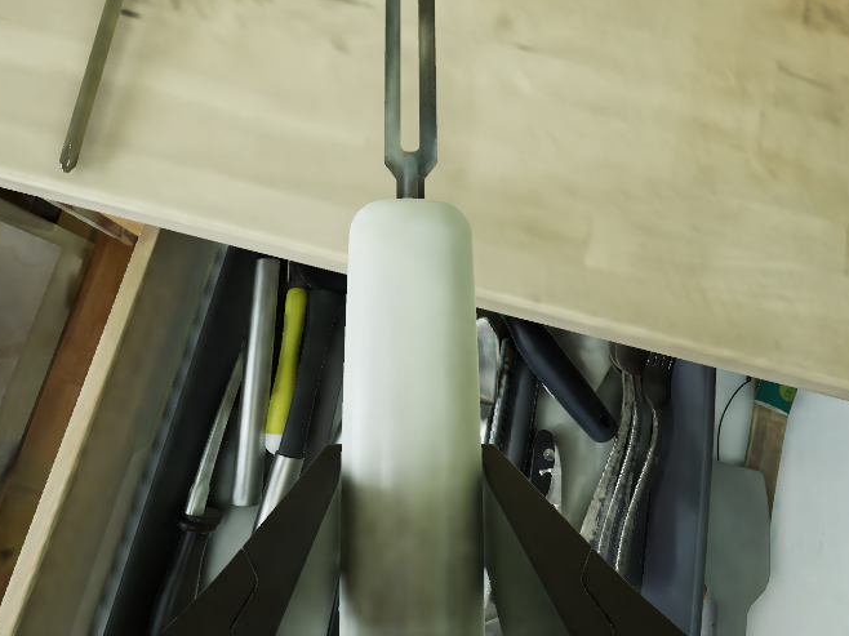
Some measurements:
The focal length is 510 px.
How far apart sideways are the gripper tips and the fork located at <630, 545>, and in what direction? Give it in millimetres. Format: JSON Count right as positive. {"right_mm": 157}
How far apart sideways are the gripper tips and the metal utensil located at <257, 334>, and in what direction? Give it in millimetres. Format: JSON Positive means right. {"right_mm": -94}
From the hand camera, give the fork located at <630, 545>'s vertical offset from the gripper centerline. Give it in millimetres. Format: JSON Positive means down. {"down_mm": 212}
